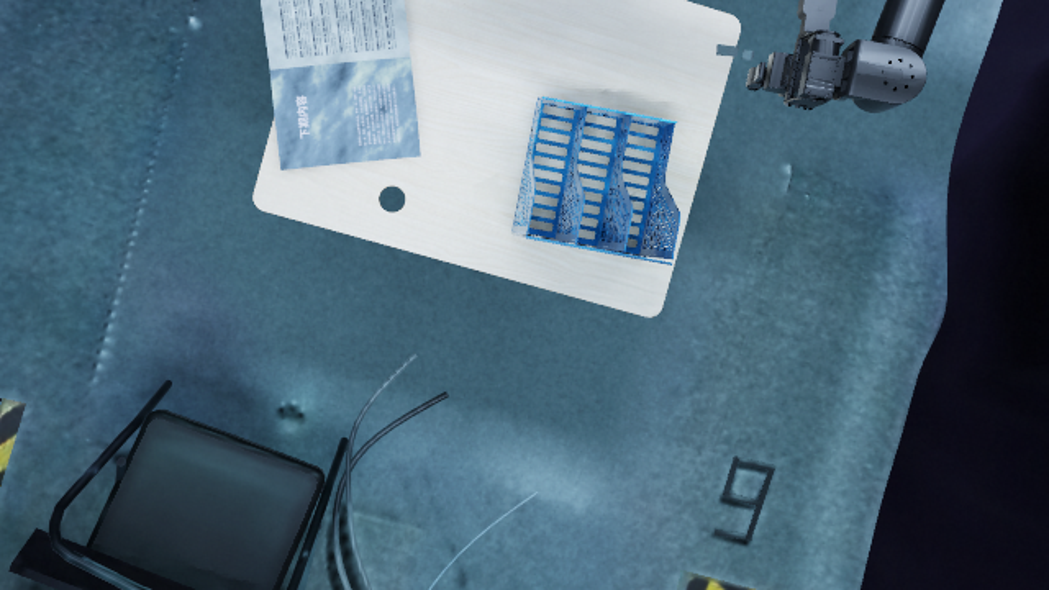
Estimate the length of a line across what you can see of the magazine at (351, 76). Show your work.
Real size ≈ 25.9 cm
Edges: (272, 86), (412, 70)
Size in pixels = √((412 − 272)² + (86 − 70)²) = 141 px
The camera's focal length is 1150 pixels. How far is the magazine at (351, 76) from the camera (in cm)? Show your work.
Distance = focal length × real size ÷ size in pixels = 1150 × 25.9 ÷ 141 = 211.2 cm
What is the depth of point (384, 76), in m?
2.127
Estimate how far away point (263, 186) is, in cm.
212.4
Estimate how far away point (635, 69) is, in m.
2.179
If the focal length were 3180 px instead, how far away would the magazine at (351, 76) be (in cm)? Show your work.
Distance = focal length × real size ÷ size in pixels = 3180 × 25.9 ÷ 141 = 584.1 cm
